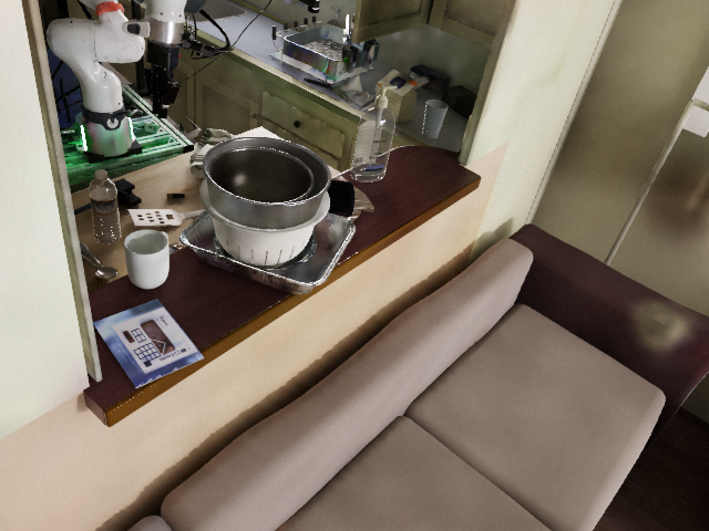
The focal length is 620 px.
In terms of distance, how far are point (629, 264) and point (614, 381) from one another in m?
0.67

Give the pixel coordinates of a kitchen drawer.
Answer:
(273, 108)

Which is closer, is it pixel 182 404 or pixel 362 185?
pixel 182 404

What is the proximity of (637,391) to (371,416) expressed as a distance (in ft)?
3.33

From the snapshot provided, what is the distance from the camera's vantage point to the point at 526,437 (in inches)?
74.35

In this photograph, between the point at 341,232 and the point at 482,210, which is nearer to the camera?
the point at 341,232

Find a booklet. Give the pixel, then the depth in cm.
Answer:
(145, 325), 115.8 cm

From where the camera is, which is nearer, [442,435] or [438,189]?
[438,189]

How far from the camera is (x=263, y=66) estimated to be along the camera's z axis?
260.7 centimetres

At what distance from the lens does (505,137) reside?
1.99m

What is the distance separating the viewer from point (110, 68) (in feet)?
8.18

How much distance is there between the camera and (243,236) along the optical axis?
1209 millimetres

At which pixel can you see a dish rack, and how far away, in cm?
[306, 37], 272.5 cm

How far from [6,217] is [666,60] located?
86.88 inches

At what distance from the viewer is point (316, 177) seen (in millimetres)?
1317

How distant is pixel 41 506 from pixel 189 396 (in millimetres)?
329

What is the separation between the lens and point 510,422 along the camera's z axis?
1925mm

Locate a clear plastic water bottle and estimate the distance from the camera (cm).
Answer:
(106, 214), 149.8 cm

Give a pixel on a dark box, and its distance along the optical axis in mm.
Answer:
(440, 77), 2632 mm

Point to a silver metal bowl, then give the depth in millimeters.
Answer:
[258, 214], 1160 millimeters

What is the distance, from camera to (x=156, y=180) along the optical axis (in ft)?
5.96

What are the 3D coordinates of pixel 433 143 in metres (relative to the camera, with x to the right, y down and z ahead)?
(0.296, -0.457, 2.307)

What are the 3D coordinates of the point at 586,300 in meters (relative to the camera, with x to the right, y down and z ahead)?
(0.834, 0.125, 2.221)
